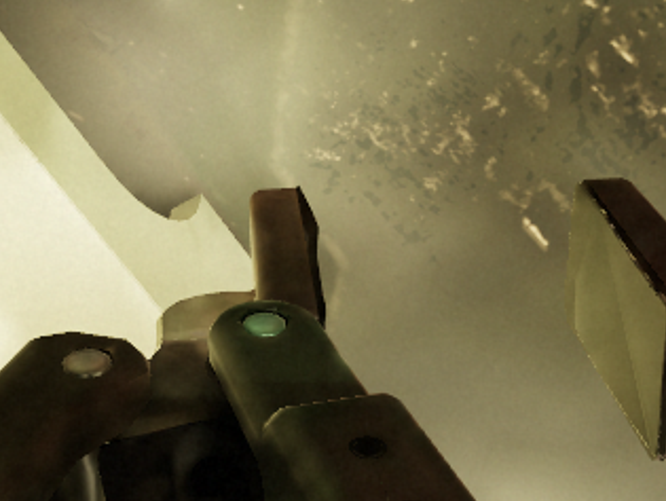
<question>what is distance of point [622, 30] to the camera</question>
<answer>about 0.380 meters</answer>
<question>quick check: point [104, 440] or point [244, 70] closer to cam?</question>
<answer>point [104, 440]</answer>
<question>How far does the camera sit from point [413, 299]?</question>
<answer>about 0.428 meters</answer>
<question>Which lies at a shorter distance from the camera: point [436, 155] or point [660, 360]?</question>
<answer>point [660, 360]</answer>
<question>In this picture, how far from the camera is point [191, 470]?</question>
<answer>about 0.124 meters</answer>
